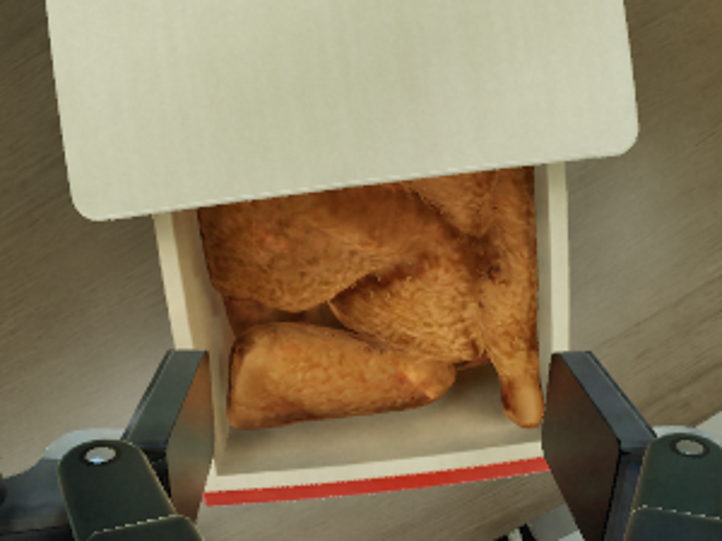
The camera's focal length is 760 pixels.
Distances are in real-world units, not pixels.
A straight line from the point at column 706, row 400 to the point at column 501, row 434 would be 0.142 m long.
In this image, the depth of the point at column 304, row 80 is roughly 0.180 m.
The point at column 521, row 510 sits 0.323 m from the camera.
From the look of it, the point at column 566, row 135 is 0.184 m from the camera.
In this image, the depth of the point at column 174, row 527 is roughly 0.071 m.
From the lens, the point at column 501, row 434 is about 0.230 m away.
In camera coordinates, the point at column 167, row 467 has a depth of 0.099 m.
